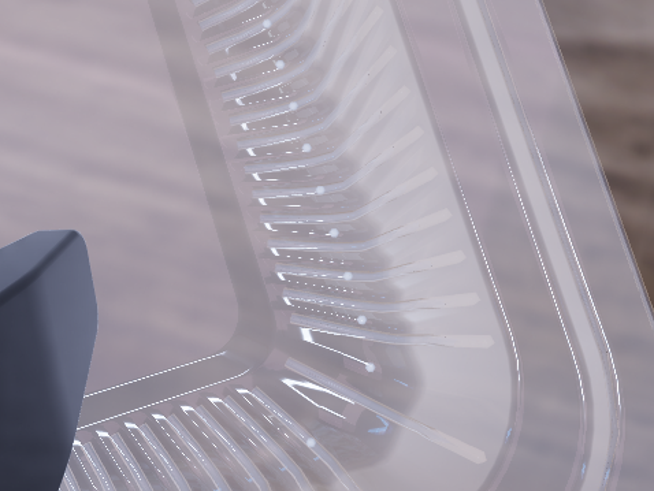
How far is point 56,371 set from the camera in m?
0.101

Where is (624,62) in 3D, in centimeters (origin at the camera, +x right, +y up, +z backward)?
(3.5, 2.2, -13.8)

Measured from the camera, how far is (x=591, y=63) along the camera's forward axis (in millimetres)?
138

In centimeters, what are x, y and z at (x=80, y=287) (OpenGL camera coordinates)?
(-2.2, -0.4, -10.8)

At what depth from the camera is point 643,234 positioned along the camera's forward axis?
13.5cm

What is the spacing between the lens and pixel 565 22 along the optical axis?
139 millimetres

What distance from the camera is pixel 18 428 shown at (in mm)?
94

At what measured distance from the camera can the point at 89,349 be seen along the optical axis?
0.363 ft

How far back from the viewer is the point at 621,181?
0.445 ft

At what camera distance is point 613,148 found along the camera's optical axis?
0.136 metres

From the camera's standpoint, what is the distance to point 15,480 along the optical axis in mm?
94
